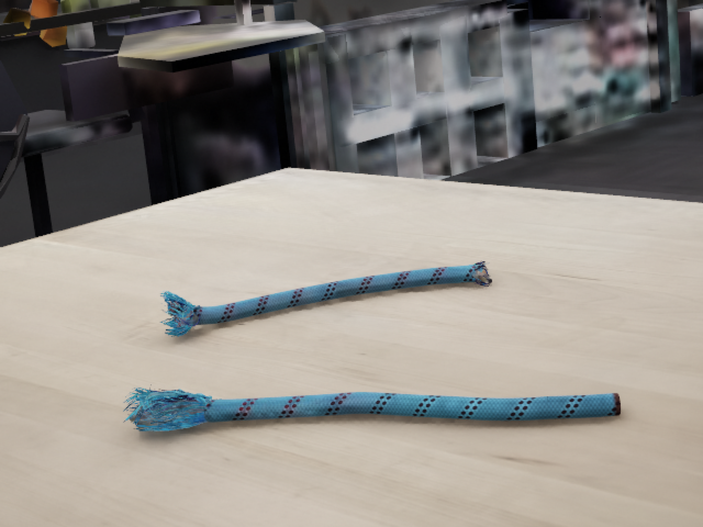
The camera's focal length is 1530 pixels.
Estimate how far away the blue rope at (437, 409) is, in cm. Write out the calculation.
Actual size: about 27.5 cm
Endpoints: (125, 409), (620, 409)
Size in the image = 620 - 125 = 495 px
Distance from the camera = focal length * actual size / size in the image = 1530 * 27.5 / 495 = 85.0 cm
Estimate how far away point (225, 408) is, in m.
0.86
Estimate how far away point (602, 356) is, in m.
0.92
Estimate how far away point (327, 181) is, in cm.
152.7
